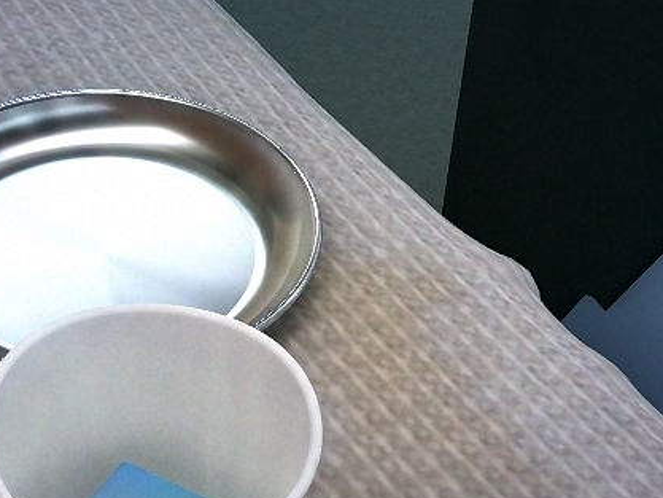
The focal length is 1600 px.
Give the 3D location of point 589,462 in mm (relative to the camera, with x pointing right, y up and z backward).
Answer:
(74, -61, -459)

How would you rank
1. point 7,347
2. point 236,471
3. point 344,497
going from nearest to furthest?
point 236,471 → point 344,497 → point 7,347

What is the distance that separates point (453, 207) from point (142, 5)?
30.6 cm

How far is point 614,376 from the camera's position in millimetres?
491

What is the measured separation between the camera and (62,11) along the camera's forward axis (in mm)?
616

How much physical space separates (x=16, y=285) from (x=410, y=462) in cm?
13.5

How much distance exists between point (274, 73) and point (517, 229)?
10.57 inches

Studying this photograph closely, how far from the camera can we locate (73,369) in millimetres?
373

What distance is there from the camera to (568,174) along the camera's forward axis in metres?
0.778

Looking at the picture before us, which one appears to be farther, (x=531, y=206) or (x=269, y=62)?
(x=531, y=206)

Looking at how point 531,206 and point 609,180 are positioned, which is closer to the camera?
point 609,180

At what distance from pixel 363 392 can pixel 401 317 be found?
0.116 feet

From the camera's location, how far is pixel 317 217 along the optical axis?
1.663ft

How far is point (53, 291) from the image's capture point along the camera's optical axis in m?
0.494

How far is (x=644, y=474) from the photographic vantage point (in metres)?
0.456

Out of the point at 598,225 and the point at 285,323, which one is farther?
the point at 598,225

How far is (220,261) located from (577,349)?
0.381 feet

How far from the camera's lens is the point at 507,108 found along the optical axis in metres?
0.809

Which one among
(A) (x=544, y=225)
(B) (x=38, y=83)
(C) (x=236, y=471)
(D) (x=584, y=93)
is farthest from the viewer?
(A) (x=544, y=225)

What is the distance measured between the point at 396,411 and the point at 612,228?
1.035ft

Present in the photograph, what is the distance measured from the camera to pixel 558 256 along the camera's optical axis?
80.6 centimetres

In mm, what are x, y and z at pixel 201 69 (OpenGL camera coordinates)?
(-48, 66, -594)

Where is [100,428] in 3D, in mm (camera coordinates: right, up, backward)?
(-55, -43, -387)
